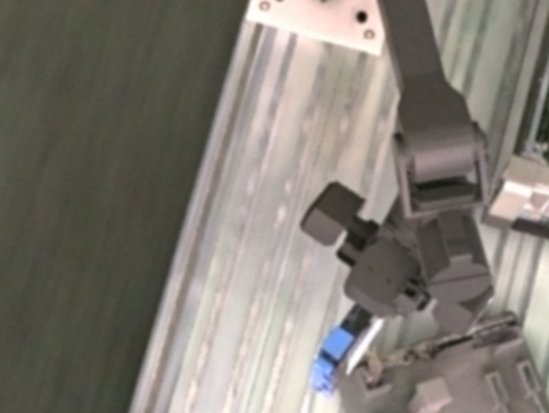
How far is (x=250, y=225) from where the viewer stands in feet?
8.20

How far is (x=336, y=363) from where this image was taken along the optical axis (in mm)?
2167

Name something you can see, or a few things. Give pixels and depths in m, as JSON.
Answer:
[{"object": "expansion card", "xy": [483, 335], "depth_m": 2.400}, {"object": "hard drive", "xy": [353, 328], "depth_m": 2.176}]

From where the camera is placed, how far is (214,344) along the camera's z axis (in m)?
2.47

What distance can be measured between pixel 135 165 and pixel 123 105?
9.2cm

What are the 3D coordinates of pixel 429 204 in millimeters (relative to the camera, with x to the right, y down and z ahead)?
(135, -1, 2007)

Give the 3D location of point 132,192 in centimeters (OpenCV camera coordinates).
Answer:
(-20.7, -2.1, 335.4)

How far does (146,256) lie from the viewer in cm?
333.3

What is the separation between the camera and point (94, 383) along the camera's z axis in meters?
3.29

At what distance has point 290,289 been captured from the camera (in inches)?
97.84

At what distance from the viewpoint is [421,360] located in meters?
2.47

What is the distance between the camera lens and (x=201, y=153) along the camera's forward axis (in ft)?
11.06
